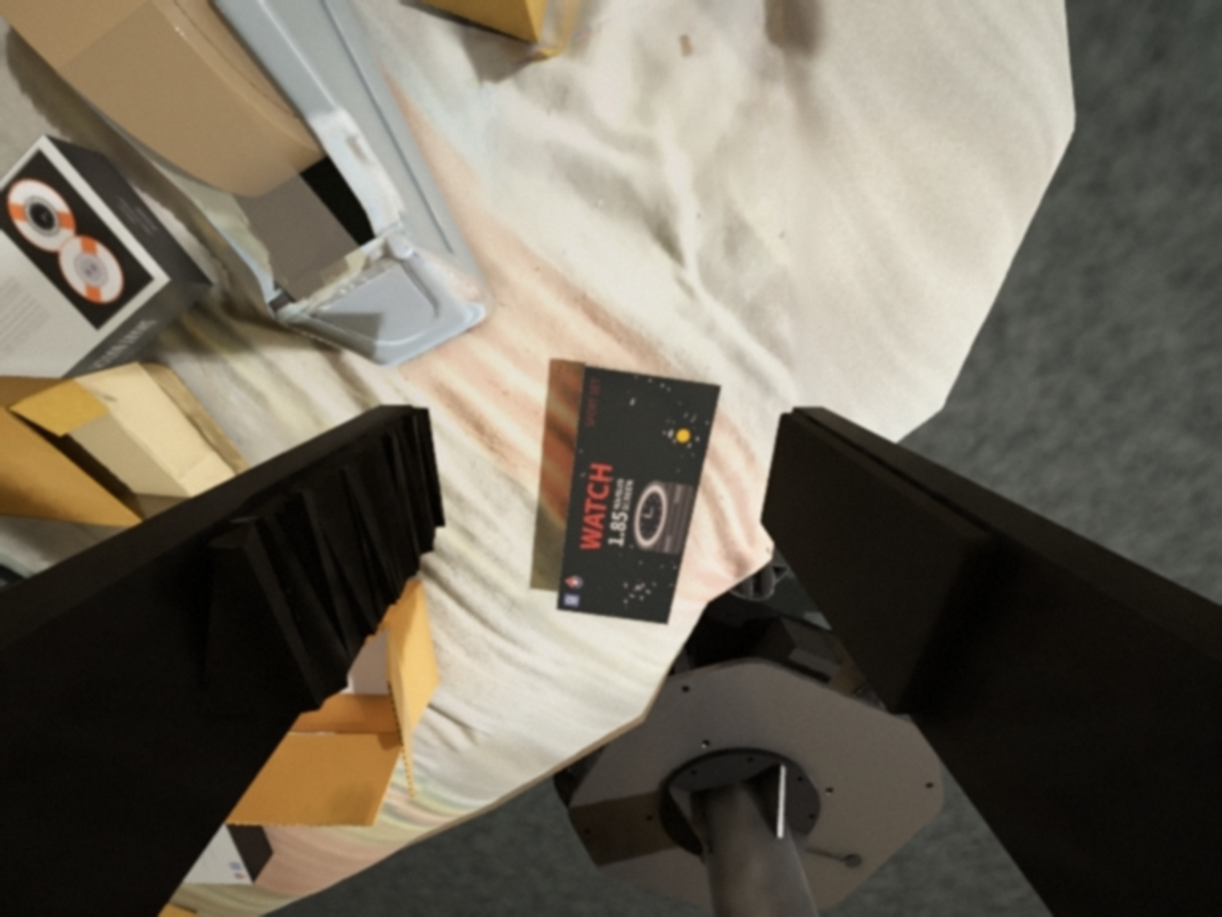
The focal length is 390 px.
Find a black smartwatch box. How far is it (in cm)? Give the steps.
Location: (621, 421)
Endpoints: (569, 486), (695, 504)
Size in the image = √((695 − 569)² + (504 − 486)²) = 127 px
Physical size ≈ 9.4 cm
Depth = focal length × physical size / size in the image = 390 × 9.4 / 127 = 28.9 cm
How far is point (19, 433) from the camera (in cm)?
22.9
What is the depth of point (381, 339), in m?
0.257
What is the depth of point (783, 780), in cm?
56.3
